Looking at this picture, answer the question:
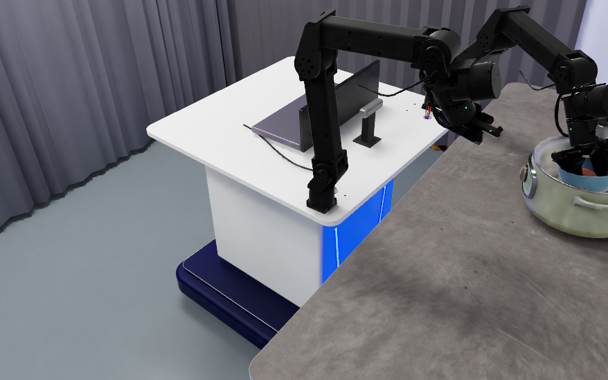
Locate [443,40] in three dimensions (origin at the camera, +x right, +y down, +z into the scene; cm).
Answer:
(23.6, -25.3, 91.0)

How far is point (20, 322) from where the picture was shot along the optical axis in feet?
6.62

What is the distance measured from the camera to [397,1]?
2643 millimetres

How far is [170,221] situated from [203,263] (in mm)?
560

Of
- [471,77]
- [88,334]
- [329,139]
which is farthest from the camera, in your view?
[88,334]

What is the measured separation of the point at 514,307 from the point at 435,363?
20.8 centimetres

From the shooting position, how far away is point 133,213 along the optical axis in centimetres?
255.9

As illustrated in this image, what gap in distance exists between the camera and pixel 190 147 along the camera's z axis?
151.4 cm

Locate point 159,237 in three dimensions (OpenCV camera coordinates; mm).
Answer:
(-653, 216, 2403)

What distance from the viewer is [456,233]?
3.908 ft

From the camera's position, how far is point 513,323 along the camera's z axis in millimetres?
982

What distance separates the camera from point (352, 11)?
9.226 ft

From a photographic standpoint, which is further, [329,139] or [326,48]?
[329,139]

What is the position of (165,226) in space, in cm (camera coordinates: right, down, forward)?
(-64.2, 17.0, 246.7)

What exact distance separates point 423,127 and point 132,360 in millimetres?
1261

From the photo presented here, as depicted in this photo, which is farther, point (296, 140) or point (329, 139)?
point (296, 140)

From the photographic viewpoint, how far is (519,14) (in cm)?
127.5

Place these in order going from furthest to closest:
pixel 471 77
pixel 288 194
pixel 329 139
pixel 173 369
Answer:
pixel 173 369, pixel 288 194, pixel 329 139, pixel 471 77

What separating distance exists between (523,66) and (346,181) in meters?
1.50

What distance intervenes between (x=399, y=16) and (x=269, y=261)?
5.064 feet

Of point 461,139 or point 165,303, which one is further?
point 165,303

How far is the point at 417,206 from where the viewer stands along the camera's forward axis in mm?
1276

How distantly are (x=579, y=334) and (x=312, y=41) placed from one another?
714mm
